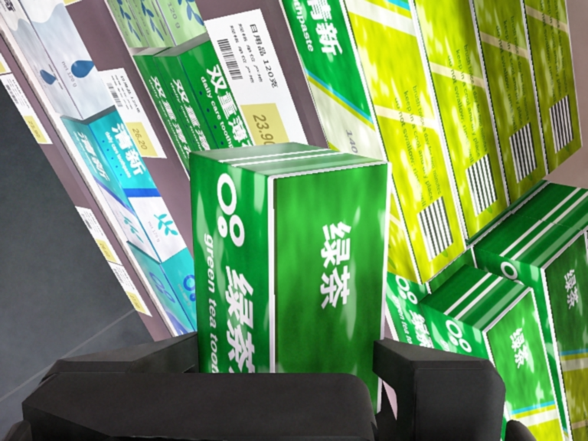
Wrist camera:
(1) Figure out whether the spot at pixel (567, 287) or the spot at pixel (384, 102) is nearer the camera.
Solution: the spot at pixel (384, 102)
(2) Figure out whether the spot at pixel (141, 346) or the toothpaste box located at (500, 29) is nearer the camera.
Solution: the spot at pixel (141, 346)
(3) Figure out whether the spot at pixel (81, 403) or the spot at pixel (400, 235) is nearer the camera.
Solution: the spot at pixel (81, 403)
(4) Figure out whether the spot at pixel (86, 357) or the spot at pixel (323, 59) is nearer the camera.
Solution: the spot at pixel (86, 357)
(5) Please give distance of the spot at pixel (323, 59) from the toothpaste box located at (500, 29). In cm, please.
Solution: 10.1 centimeters
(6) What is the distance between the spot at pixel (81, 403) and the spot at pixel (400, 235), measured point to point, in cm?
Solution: 21.5 centimeters
